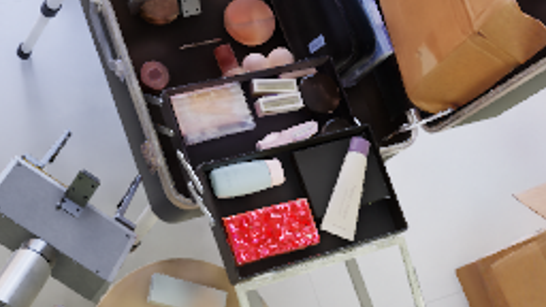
- Is the rectangular box at x=214, y=303 less than 0.8 m away from where the picture was taken?
- No.
- distance camera the pale blue cosmetic container at x=252, y=173
Answer in metres.
- 1.41 m.
- Estimate depth: the dark round compact at x=312, y=92. Answer in metres.
- 1.52 m.
- does the camera sit more than 0.68 m from pixel x=348, y=220
- Yes.
